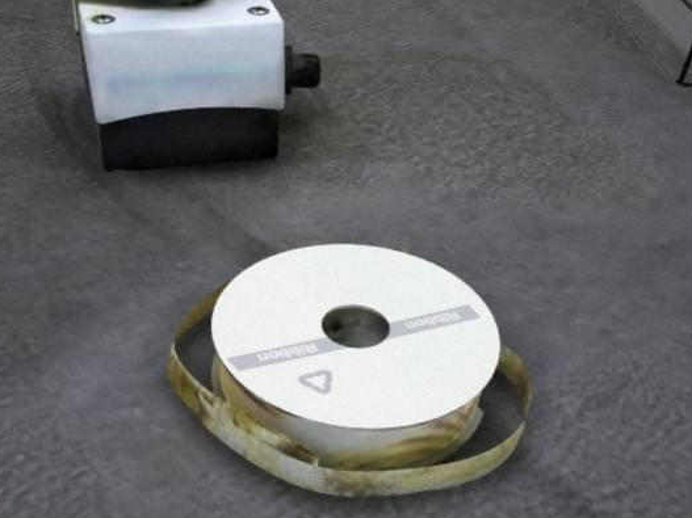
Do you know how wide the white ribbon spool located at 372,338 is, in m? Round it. 0.11
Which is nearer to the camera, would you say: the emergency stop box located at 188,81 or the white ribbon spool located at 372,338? white ribbon spool
